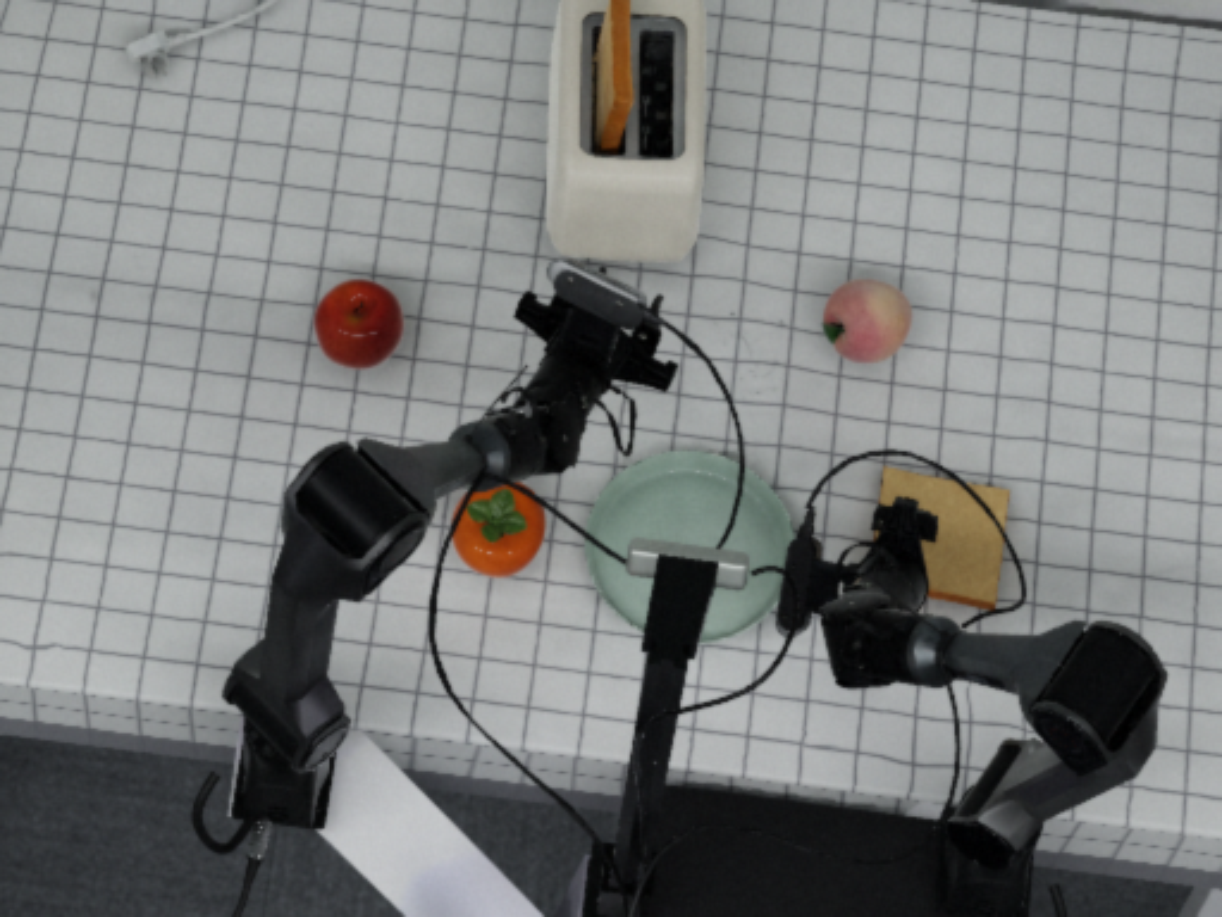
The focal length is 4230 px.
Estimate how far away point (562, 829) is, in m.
4.375
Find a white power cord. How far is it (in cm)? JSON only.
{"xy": [156, 41], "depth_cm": 384.4}
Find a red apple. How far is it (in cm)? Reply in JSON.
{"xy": [363, 309], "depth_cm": 370.2}
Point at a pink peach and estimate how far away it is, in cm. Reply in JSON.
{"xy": [881, 311], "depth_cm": 372.6}
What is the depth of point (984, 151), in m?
3.884
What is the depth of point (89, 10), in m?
3.890
